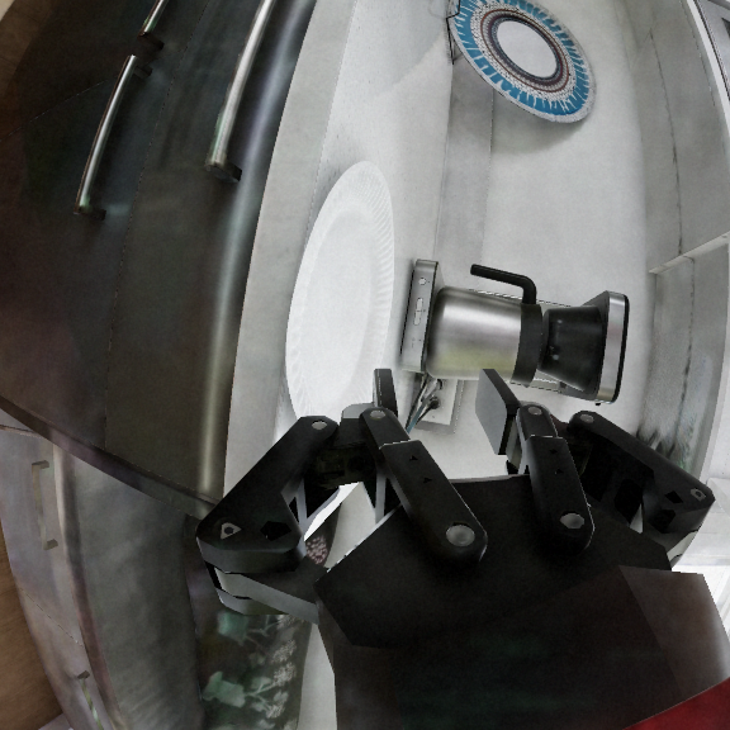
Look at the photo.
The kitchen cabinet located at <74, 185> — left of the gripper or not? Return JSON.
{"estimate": true}
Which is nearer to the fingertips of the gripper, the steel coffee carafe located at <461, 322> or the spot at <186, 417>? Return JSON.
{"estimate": "spot at <186, 417>"}
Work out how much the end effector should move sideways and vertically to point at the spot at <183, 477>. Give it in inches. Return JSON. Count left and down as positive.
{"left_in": 6.6, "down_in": 4.4}
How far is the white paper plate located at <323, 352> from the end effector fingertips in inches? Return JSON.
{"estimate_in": 4.8}
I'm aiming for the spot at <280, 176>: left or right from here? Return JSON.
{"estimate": "left"}
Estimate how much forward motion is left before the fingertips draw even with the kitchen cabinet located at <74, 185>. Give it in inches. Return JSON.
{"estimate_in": 8.6}
